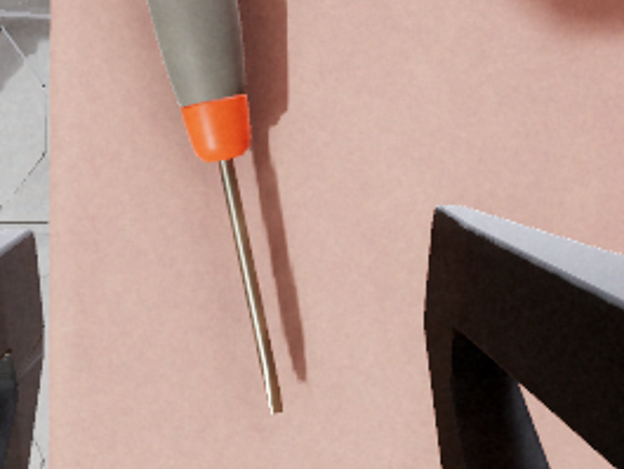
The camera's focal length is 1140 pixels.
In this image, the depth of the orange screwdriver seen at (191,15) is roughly 6.8 in.
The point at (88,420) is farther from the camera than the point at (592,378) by 4.8 in.
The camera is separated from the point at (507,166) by 7.5 in.
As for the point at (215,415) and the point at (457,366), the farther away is the point at (215,415).
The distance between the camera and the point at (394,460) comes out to 7.6 in.
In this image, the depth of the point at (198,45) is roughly 6.8 in.
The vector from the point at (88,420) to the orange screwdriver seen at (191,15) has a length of 2.8 in.
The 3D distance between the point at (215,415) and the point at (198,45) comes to 2.5 in.
